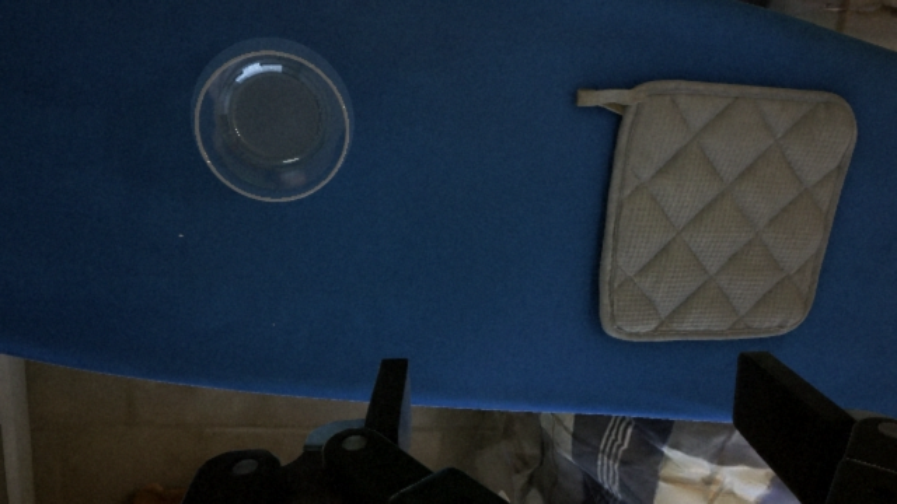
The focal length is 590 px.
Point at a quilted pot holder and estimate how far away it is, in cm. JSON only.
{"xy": [715, 248], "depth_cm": 47.3}
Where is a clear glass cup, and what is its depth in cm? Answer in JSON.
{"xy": [272, 118], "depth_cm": 37.0}
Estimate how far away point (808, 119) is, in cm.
46.1
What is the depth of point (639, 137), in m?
0.430
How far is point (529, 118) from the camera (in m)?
0.416
